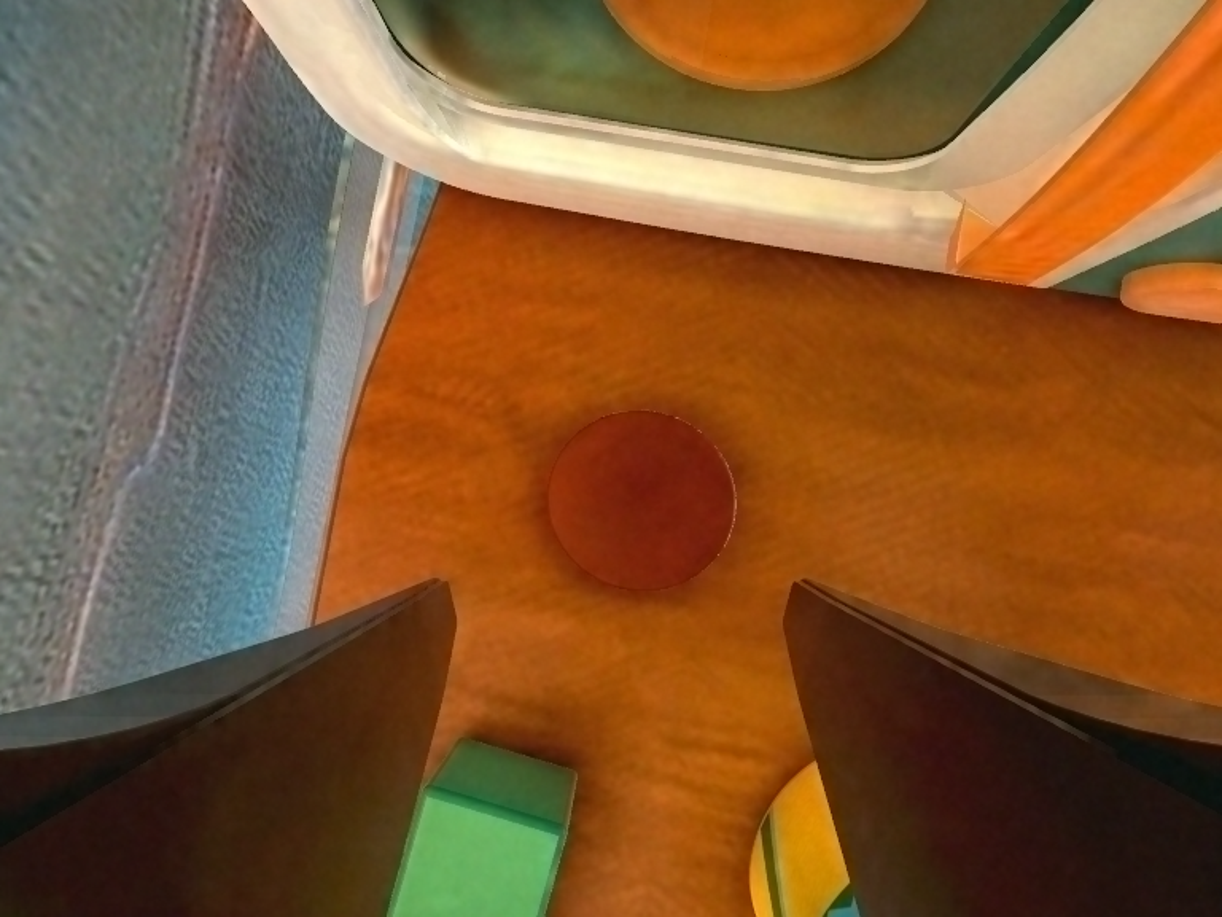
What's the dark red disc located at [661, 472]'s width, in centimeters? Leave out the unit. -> 4
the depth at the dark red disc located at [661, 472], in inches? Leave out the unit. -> 6
